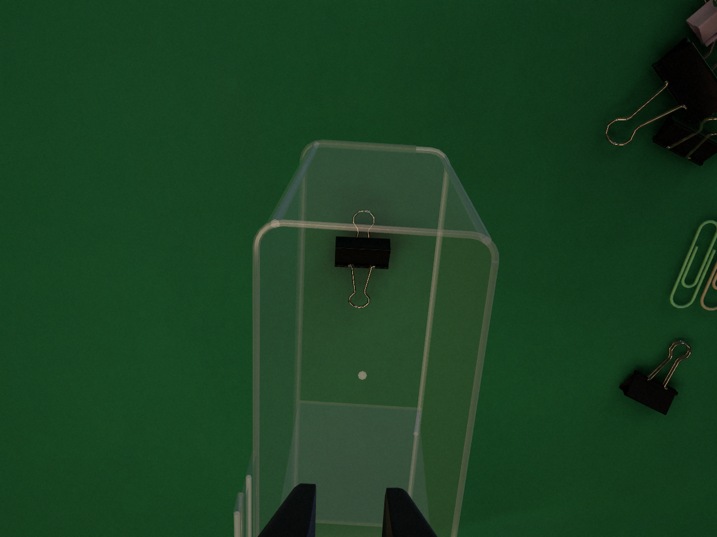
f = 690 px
Would you say the end effector should go up or down, in its camera view, to point directly at point (132, 238)?
=> Nudge it up.
How far ahead of your fingertips is the black binder clip @ (656, 399), counting only the way the gripper faces?
=> 9.2 centimetres in the pointing direction.
How big is the sideways gap from the hand to the black binder clip @ (656, 399), and which way?
=> My estimate is 9.2 centimetres to the right.
Is point (169, 386) on the gripper's line, within 3.7 centimetres? (yes/no)
=> No
Are my fingertips within 20 centimetres of point (487, 179)? (yes/no)
=> Yes
In gripper-forward terms, how far away is point (132, 238) from the tips?
=> About 9.8 centimetres.
What forward advance puts the fingertips level with point (169, 386)?
=> Approx. 9.9 centimetres.
